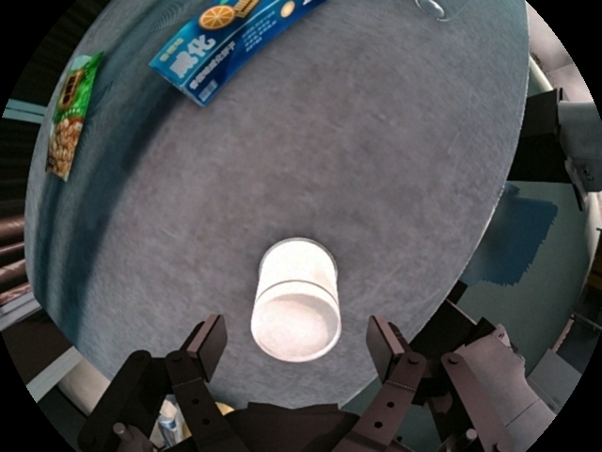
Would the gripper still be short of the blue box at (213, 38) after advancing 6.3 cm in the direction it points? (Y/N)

N.

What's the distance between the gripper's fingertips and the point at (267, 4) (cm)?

24.6 cm.

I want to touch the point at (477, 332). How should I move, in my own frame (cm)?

24.6 cm right, then 10.1 cm down, then 6.8 cm forward.

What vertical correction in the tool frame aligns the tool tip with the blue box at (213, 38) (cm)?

20.8 cm up.

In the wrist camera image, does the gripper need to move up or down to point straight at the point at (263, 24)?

Up.

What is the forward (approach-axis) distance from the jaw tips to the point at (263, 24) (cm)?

5.1 cm.

